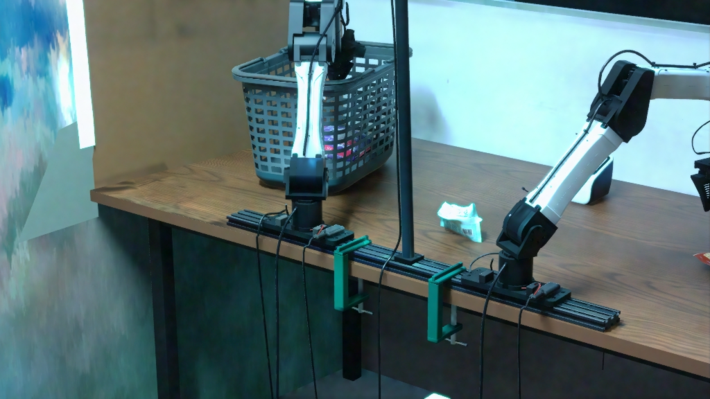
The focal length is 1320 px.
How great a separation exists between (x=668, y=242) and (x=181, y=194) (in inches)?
42.76

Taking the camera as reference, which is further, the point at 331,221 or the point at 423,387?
the point at 423,387

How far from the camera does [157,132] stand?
10.313 ft

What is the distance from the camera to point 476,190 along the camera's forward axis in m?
3.02

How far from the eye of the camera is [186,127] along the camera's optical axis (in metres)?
3.20

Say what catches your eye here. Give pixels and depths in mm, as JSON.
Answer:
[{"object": "grey plastic basket", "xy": [354, 172], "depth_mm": 3020}]

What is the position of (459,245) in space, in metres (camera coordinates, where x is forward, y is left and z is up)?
(2.676, -0.212, -0.094)

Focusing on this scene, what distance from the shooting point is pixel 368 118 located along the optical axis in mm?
3022

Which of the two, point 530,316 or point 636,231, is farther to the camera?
point 636,231

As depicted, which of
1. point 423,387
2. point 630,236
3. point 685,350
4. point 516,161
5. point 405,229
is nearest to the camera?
point 685,350

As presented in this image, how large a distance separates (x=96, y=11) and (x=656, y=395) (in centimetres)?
162.6

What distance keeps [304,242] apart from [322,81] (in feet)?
1.08

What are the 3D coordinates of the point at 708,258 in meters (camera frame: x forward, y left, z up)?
(2.533, -0.680, -0.113)

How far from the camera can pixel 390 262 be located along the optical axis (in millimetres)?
2533

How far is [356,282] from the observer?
3.67 meters

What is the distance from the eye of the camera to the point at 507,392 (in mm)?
3517

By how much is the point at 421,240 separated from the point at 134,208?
0.68 metres

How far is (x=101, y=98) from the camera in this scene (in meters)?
3.01
